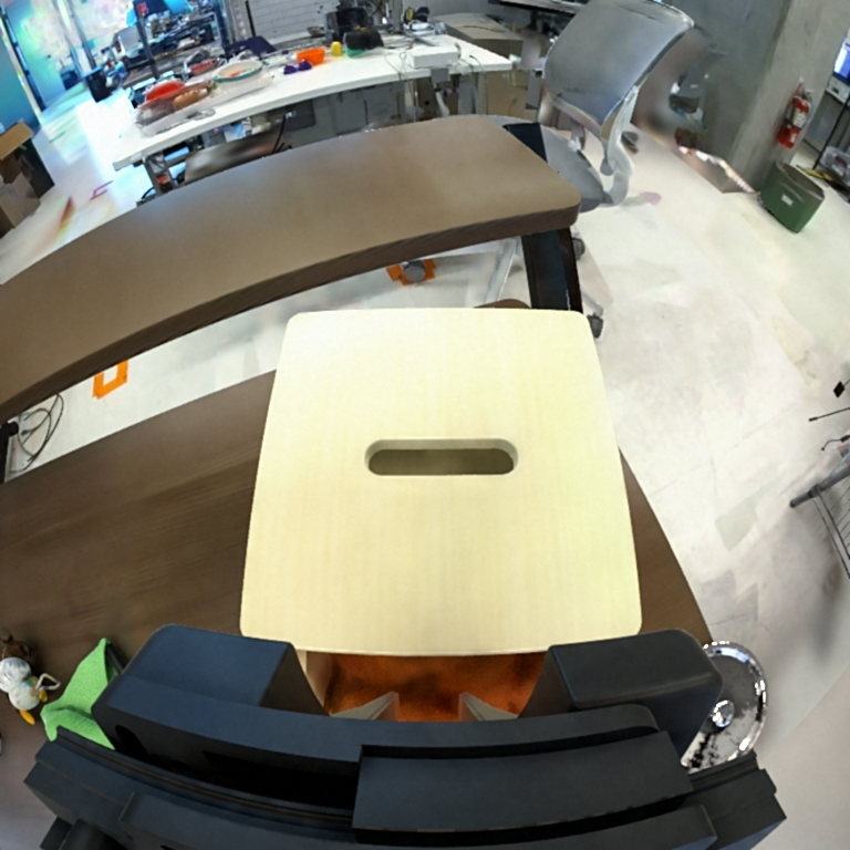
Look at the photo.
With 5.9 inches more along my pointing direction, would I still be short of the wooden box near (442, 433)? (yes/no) No.
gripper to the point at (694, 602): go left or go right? Right.
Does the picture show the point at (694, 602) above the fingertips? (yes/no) Yes.
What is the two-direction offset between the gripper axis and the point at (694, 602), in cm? Right 17.6 centimetres and down 4.3 centimetres.
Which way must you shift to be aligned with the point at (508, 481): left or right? Right.
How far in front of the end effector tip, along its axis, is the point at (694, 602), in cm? 9.5 centimetres.
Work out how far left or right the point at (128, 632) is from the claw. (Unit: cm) Left 20.6 centimetres.
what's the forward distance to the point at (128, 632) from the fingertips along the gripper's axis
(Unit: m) 0.075 metres.
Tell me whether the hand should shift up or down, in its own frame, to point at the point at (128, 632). Down.
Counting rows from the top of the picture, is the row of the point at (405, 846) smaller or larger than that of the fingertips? Larger.
